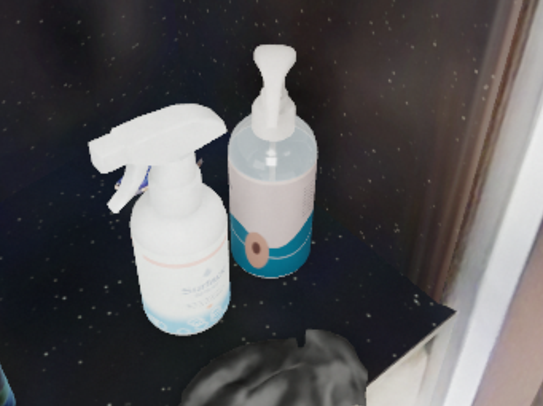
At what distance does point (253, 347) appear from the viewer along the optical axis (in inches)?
22.04

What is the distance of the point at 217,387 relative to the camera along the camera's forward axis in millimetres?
530

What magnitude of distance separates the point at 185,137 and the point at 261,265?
0.165m

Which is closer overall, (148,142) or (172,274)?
(148,142)

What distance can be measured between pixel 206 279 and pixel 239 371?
72mm

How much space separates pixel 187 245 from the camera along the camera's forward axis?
502 mm

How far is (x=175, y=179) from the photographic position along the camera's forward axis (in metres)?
0.480

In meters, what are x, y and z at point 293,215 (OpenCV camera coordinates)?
(0.017, 0.009, 0.561)

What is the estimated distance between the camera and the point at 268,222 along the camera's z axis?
56.0cm

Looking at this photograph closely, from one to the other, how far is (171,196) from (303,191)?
107 mm

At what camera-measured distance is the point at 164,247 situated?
50.2 cm

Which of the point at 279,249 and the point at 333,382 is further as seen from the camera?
the point at 279,249

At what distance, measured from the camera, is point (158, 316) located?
0.562 m

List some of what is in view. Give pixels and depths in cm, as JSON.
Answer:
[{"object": "hand rub pump bottle", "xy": [274, 225], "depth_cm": 56.2}, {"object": "white spray bottle", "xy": [172, 261], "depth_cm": 50.9}]

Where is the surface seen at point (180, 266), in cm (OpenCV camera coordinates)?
(-6.0, 4.2, 51.3)

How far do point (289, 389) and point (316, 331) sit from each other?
0.071 metres

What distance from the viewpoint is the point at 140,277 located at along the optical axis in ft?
1.794

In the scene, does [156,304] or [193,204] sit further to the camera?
[156,304]
